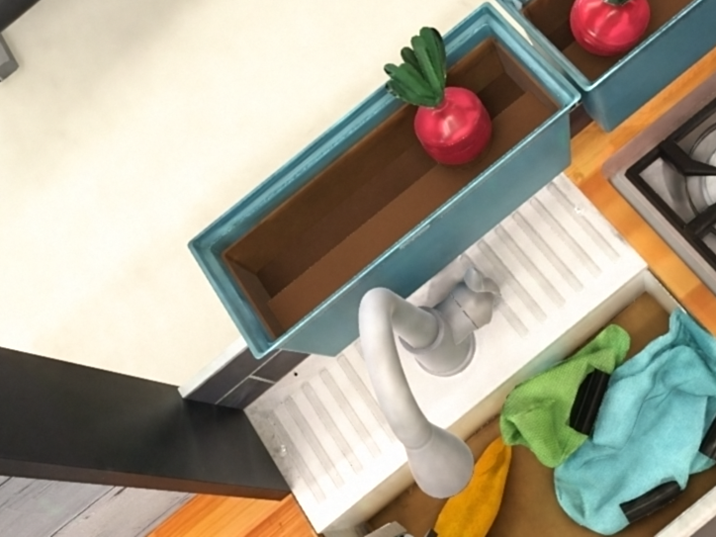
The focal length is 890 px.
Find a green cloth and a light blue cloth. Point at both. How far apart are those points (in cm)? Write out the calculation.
Green cloth: pixel (564, 410), depth ≈ 67.2 cm
Light blue cloth: pixel (660, 416), depth ≈ 68.6 cm
Offset in the image plane ≈ 7.7 cm
Depth offset = 68.6 - 67.2 = 1.4 cm
Total distance = √(offset in the image plane² + depth offset²) = √(7.7² + 1.4²) = 7.8 cm
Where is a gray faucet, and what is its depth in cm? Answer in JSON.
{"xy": [438, 472], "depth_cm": 51.3}
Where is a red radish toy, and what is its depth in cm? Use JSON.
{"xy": [450, 109], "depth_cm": 57.8}
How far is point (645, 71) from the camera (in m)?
0.61
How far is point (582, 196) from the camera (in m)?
0.71
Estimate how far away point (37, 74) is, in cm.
166.5
